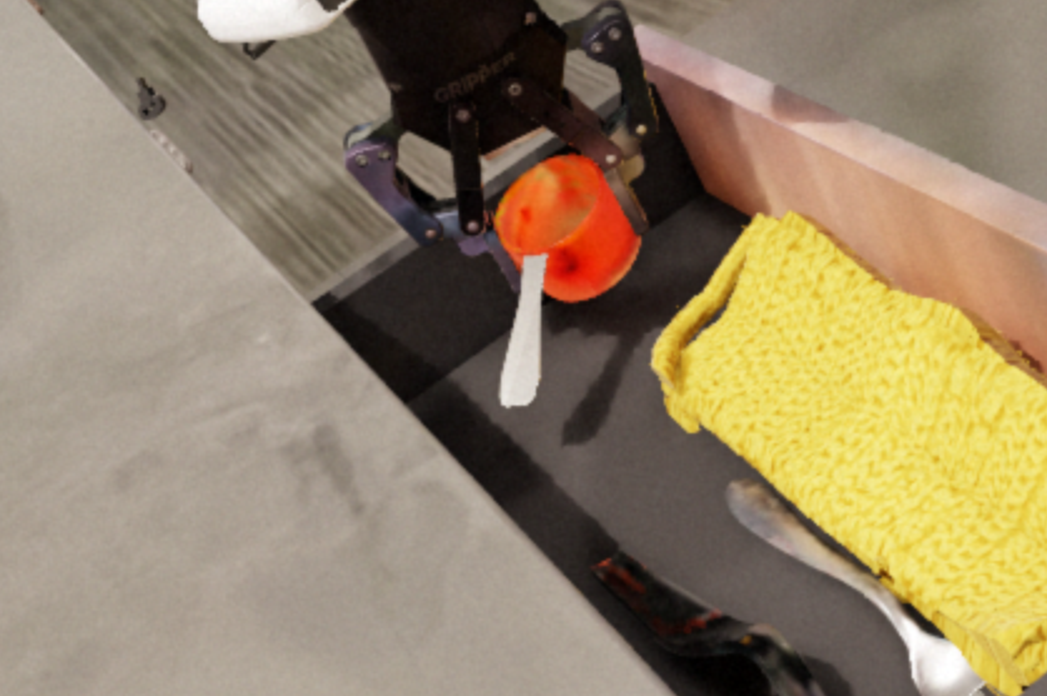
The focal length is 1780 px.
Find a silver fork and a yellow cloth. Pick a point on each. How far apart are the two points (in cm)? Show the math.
Silver fork: pixel (933, 682), depth ≈ 60.5 cm
Yellow cloth: pixel (955, 436), depth ≈ 65.9 cm
Offset across the image ≈ 8.0 cm
Depth offset = 65.9 - 60.5 = 5.4 cm
Distance = √(offset across the image² + depth offset²) = √(8.0² + 5.4²) = 9.7 cm
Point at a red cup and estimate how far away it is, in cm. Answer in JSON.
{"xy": [564, 241], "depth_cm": 78.9}
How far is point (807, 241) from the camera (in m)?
0.759
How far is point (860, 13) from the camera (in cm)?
272.7
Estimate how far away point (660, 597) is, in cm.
68.8
